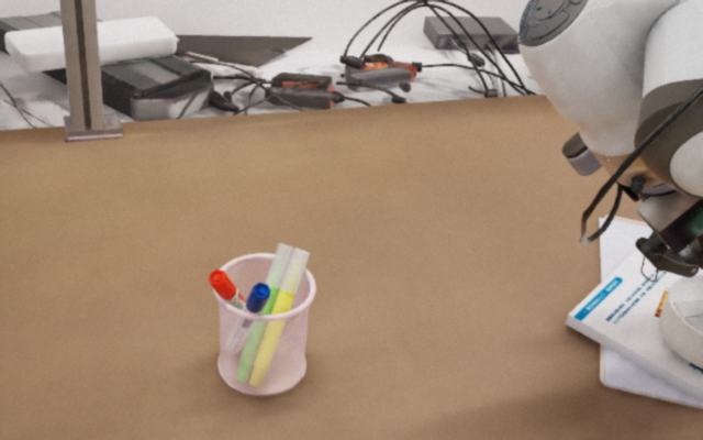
Question: Estimate how far from the lens the white clipboard at (610, 365) is. Give it in mm. Number only.
Answer: 878

Question: Estimate the true distance between the white rectangular box at (141, 40) and the pink pen cup at (258, 348). Give it in mm. Number only.
Answer: 637

Question: Distance of pixel (601, 133) relative to the blue capped marker at (255, 305) (mm)? Number only.
Answer: 305

Question: How far away from the viewer does the white rectangular box at (141, 40) sit (mm)? Number only.
Answer: 1256

Question: From the camera's point of view, is pixel (692, 167) or the yellow highlighter at (292, 284) farther away?
Answer: yellow highlighter at (292, 284)

Question: From where the camera stands, is the pink pen cup at (258, 348) or pixel (364, 116) closer?
Answer: pink pen cup at (258, 348)

Question: Is pixel (75, 429) farther from the camera than pixel (368, 168), or is it the other way around?
Answer: pixel (368, 168)

Question: If I'm looking through this camera, how far away is the blue capped marker at (255, 305) (mm)? Number only.
Answer: 735

